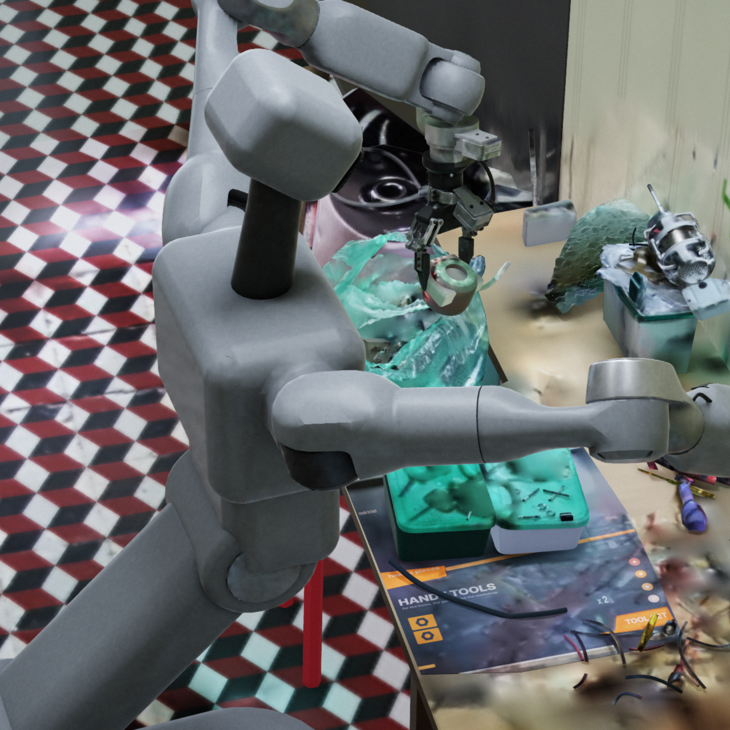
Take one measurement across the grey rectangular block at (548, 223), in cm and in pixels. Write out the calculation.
Physical size: about 9.2 cm
Edge pixels: (522, 230), (576, 217)
Apparent size = sqrt((576 - 522)^2 + (230 - 217)^2) = 56 px
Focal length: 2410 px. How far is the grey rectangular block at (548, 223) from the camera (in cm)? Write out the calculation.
Depth = focal length * physical size / apparent size = 2410 * 9.2 / 56 = 395.9 cm
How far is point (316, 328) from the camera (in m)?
2.807
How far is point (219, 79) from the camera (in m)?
2.752
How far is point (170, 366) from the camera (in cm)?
296.6
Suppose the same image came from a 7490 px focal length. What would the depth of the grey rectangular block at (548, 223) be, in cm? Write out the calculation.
Depth = focal length * physical size / apparent size = 7490 * 9.2 / 56 = 1230.5 cm
